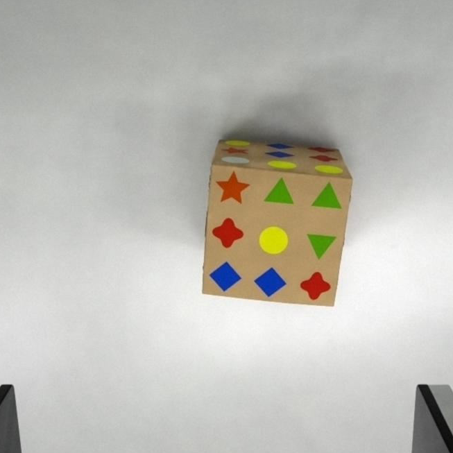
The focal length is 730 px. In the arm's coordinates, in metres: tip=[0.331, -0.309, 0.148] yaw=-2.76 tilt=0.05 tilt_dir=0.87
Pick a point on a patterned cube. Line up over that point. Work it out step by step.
Patterned cube: at (295, 230)
Spot straight below the gripper: (241, 237)
Offset right in the image ~ 0.020 m
Offset up in the image ~ 0.003 m
Image right, in the arm's axes = (cos(yaw), sin(yaw)) = (cos(-2.76), sin(-2.76)) = (-0.928, -0.372)
Image up, in the arm's axes = (-sin(yaw), cos(yaw)) = (0.372, -0.928)
Move = offset right * image right + offset up * image up = 0.020 * (-0.928, -0.372) + 0.003 * (0.372, -0.928) = (-0.017, -0.010) m
New position = tip + move = (0.331, -0.309) + (-0.017, -0.010) = (0.314, -0.319) m
Length of the move = sqrt((-0.017)**2 + (-0.010)**2) = 0.01972 m
Lined up before the move (within 0.02 m)? 0.01972 < 0.02, so yes
